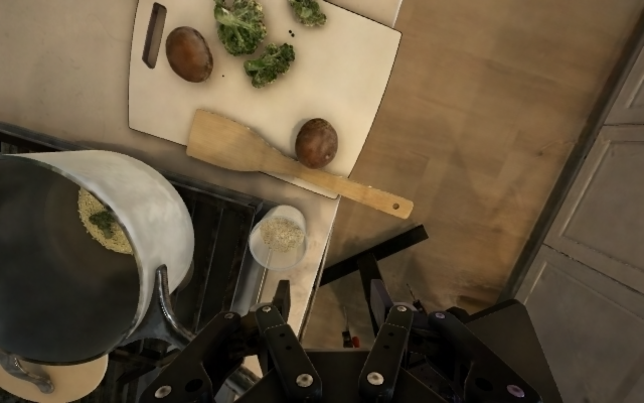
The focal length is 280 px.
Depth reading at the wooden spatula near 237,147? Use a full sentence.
Seen from the camera, the wooden spatula near 237,147 lies at a depth of 0.352 m.
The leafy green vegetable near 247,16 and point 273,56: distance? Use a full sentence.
The distance of the leafy green vegetable near 247,16 from point 273,56 is about 0.050 m.
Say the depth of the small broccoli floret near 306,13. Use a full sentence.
The small broccoli floret near 306,13 lies at roughly 0.306 m from the camera.
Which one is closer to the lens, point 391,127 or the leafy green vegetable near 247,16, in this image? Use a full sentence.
Comparing how far point 391,127 and the leafy green vegetable near 247,16 are from the camera, the nearer is the leafy green vegetable near 247,16.
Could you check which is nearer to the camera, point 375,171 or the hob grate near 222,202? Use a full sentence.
Between the hob grate near 222,202 and point 375,171, the nearer to the camera turns out to be the hob grate near 222,202.
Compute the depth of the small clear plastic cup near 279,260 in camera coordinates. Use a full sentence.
The small clear plastic cup near 279,260 sits 0.354 m from the camera.
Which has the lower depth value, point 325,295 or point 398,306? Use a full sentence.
Between point 325,295 and point 398,306, the lens is nearest to point 398,306.
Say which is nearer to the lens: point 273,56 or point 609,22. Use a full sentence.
Between point 609,22 and point 273,56, the nearer to the camera turns out to be point 273,56.
